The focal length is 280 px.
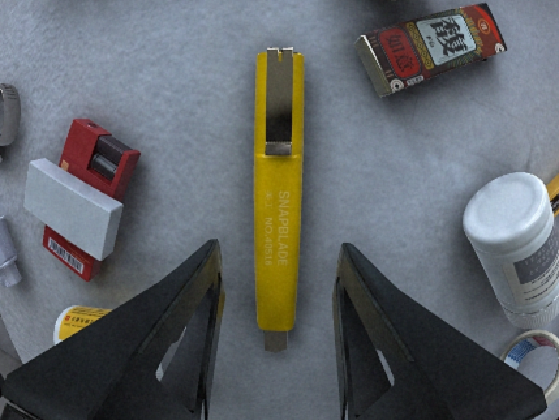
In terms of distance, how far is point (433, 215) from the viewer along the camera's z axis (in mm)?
111

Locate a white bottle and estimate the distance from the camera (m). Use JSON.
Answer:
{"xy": [511, 241], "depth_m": 0.075}

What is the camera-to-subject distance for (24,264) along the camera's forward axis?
124 millimetres

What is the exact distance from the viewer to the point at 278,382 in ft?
0.455

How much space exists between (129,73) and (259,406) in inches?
7.57

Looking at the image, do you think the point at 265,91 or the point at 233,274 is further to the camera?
the point at 233,274

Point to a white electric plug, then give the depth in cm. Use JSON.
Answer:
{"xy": [0, 260], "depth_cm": 10.7}

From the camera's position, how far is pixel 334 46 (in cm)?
9.3

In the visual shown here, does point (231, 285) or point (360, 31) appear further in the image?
point (231, 285)

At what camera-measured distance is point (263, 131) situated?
3.66 inches

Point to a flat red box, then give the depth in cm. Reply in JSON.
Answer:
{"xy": [99, 162], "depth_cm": 9.7}

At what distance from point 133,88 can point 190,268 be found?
79 mm

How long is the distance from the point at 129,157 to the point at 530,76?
192 mm

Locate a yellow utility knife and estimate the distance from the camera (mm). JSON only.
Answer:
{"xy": [280, 200], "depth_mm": 99}

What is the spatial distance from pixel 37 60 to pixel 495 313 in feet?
0.968

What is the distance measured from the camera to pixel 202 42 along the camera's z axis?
9.3 cm

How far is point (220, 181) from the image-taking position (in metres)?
0.108

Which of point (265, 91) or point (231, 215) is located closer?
point (265, 91)

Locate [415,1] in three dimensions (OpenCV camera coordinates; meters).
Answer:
(0.057, -0.087, 0.086)

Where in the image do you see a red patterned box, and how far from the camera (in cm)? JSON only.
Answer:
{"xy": [424, 59], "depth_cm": 8.3}

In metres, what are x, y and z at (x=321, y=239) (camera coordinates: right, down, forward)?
(0.017, 0.012, 0.114)

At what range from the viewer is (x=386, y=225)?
0.112 meters

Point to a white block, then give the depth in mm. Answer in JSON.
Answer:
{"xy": [74, 208], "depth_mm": 90}
